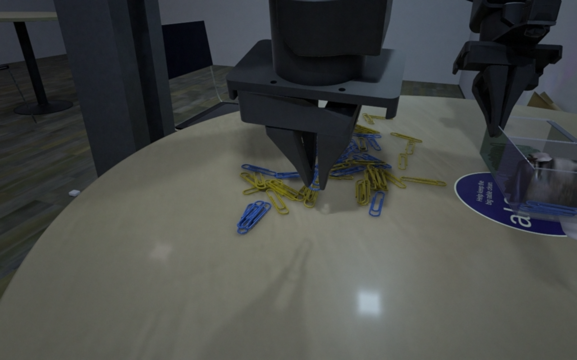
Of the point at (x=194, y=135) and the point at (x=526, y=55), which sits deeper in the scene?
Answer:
point at (x=194, y=135)
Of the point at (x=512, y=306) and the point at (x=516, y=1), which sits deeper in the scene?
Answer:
point at (x=516, y=1)
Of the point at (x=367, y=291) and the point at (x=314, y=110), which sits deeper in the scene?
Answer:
point at (x=367, y=291)
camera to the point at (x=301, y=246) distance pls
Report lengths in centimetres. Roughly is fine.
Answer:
30
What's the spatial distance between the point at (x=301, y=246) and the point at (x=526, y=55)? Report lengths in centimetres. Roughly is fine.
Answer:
36
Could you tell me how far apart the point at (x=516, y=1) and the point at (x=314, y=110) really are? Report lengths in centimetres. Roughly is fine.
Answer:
38
